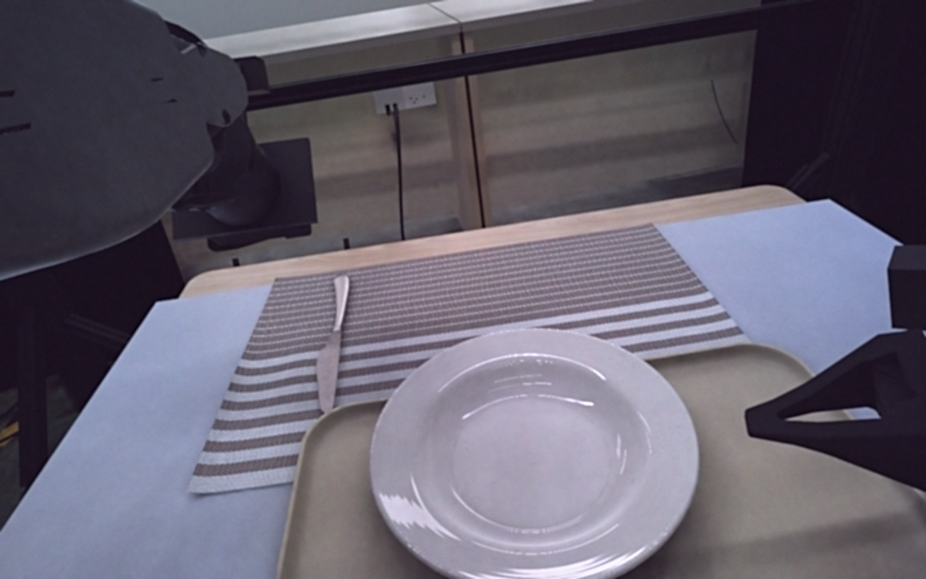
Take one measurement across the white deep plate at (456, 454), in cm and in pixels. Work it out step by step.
True size ≈ 20.5 cm
Edges: (369, 453), (699, 453)
Size in the image = 699 - 369 = 330 px
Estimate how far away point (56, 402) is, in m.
1.618
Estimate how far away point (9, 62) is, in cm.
15.4
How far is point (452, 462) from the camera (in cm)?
37.9
